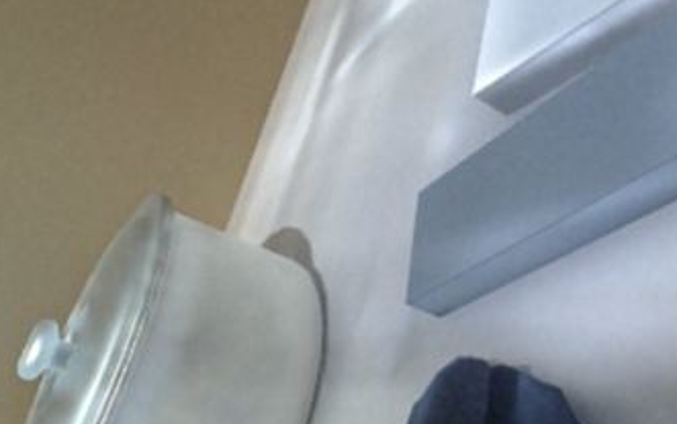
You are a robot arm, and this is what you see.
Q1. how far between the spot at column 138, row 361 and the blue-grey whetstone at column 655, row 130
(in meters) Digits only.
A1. 0.215

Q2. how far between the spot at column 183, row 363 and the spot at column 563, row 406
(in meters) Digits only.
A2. 0.169

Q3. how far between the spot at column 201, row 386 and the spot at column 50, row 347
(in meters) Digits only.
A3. 0.087

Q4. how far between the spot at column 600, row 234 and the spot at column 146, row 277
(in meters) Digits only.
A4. 0.187

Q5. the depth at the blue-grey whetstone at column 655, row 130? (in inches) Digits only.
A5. 7.4

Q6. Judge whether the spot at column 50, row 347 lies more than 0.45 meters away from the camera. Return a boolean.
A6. false

